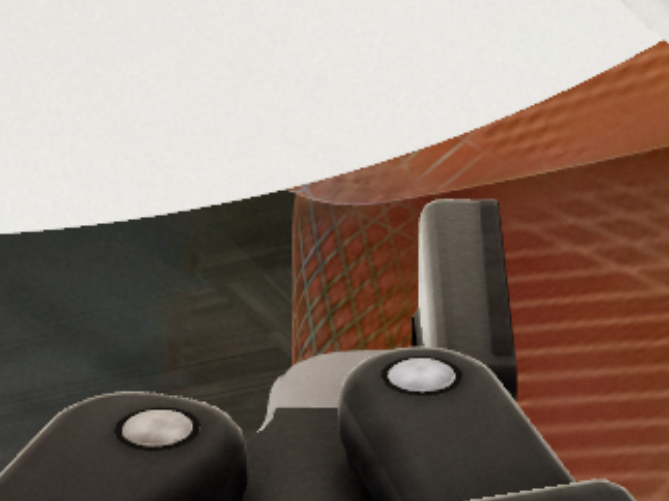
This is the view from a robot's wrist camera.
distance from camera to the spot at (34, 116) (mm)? 441
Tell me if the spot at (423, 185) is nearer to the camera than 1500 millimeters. yes
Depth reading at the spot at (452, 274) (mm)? 147
